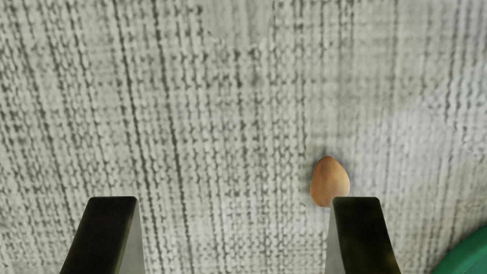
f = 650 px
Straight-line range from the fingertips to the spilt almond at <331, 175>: 9 centimetres.
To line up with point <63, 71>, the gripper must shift left.
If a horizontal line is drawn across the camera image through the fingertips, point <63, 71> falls above it.
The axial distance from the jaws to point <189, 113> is 8 centimetres.
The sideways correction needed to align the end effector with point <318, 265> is 3 centimetres right.
